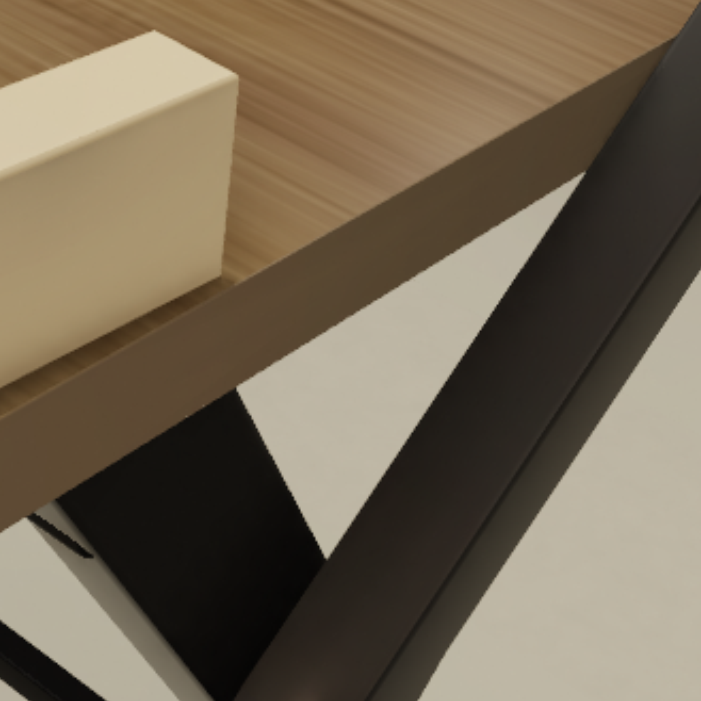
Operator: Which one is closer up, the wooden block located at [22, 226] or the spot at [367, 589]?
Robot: the wooden block located at [22, 226]
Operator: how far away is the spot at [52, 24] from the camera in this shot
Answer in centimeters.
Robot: 28.7 centimetres
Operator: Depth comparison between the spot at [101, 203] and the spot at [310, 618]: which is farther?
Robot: the spot at [310, 618]
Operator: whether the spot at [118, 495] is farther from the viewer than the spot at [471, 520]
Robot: no
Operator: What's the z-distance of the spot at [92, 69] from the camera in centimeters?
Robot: 21.6 centimetres
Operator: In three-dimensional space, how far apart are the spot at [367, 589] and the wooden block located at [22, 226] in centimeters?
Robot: 10.9 centimetres
